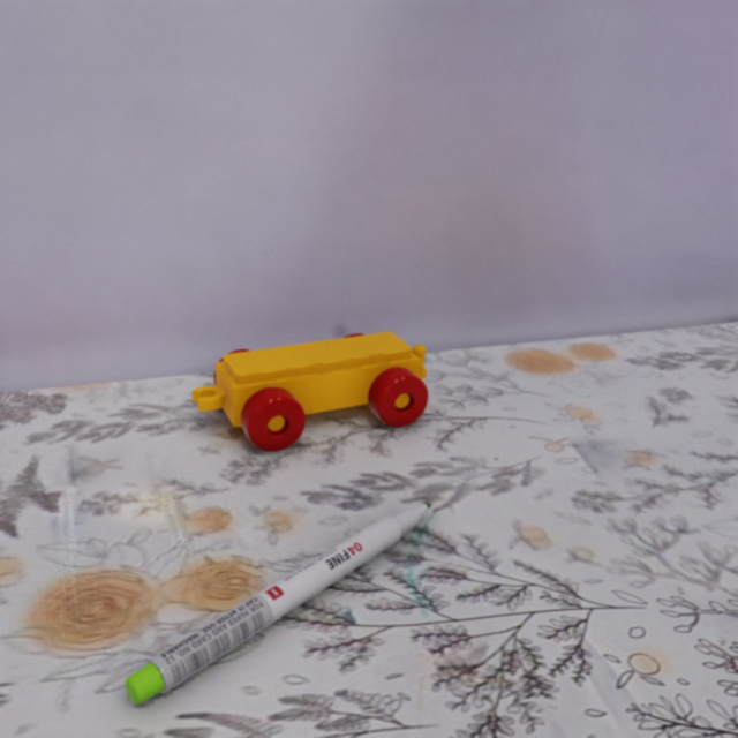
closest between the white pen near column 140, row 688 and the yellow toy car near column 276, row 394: The white pen
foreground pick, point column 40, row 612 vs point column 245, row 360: Point column 40, row 612
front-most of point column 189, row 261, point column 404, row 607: Point column 404, row 607
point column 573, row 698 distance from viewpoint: 22.6 centimetres
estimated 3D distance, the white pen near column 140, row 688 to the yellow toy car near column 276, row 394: 15.1 centimetres
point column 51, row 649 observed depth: 23.6 centimetres
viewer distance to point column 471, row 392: 41.5 centimetres
